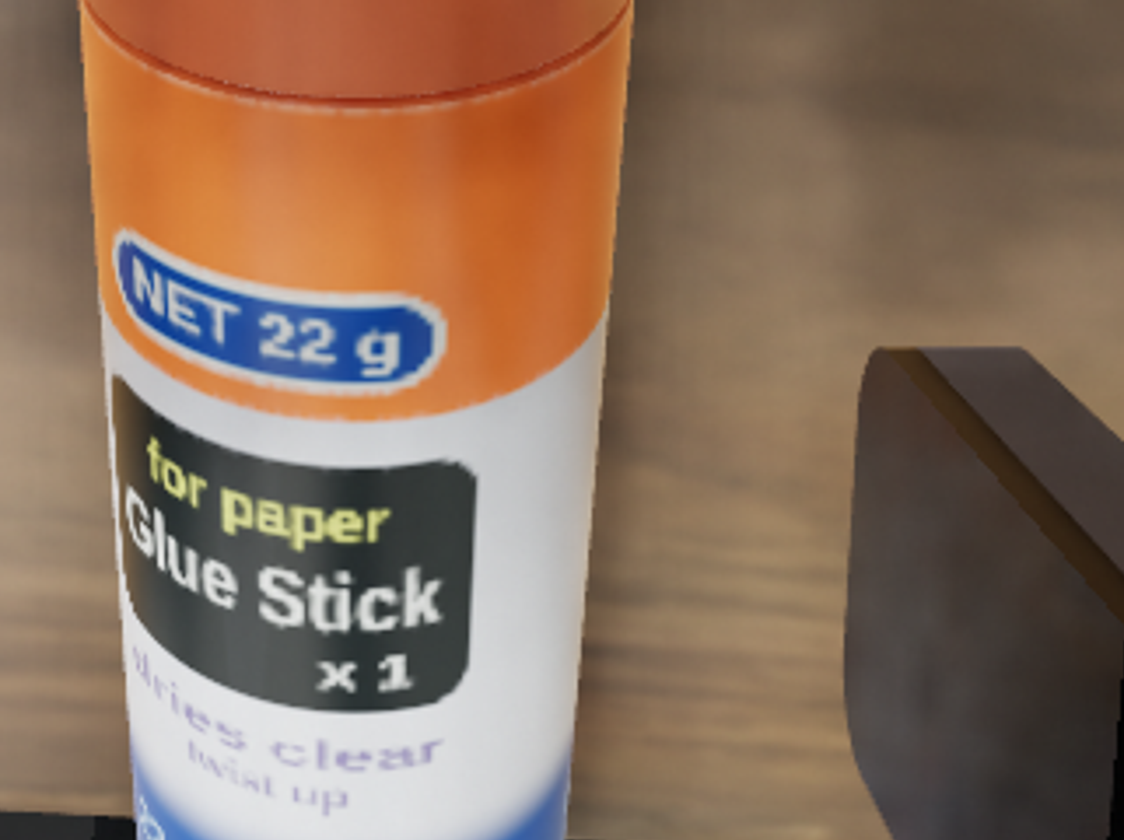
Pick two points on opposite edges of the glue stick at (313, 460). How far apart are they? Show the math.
True size ≈ 2.6 cm
Edge pixels: (112, 456), (595, 468)
Size in the image = √((595 − 112)² + (468 − 456)²) = 483 px
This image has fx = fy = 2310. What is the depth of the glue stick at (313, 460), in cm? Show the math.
Depth = focal length × true size / size in the image = 2310 × 2.6 / 483 = 12.4 cm
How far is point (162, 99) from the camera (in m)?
0.107
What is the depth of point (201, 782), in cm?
13.2
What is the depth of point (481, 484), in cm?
11.7
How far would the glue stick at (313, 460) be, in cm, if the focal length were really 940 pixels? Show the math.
Depth = focal length × true size / size in the image = 940 × 2.6 / 483 = 5.1 cm
